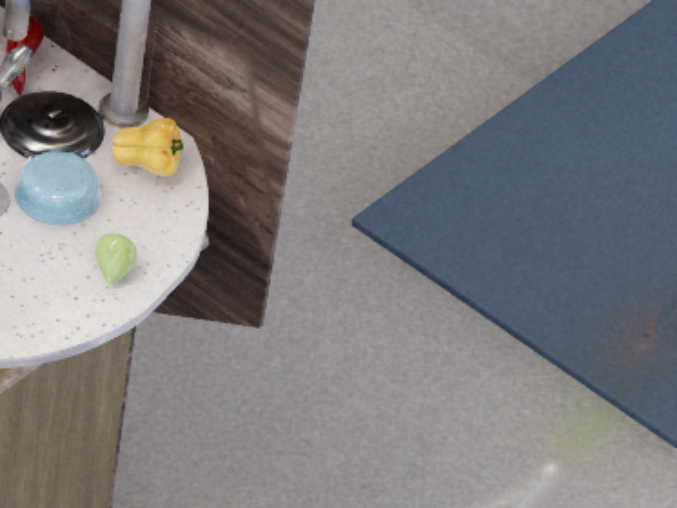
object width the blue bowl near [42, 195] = 0.07 m.
